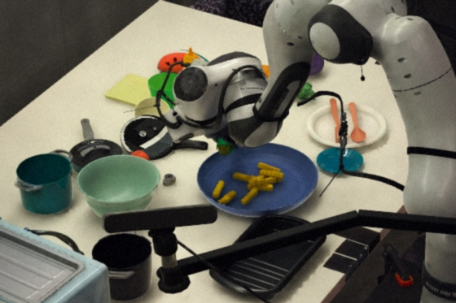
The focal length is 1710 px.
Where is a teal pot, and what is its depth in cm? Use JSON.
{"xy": [46, 191], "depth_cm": 343.4}
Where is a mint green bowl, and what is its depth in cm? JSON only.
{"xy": [131, 183], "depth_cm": 350.4}
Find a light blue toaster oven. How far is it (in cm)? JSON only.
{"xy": [82, 291], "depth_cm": 295.6}
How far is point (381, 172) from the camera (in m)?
3.578
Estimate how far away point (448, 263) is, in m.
3.023
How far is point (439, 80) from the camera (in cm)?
288.2
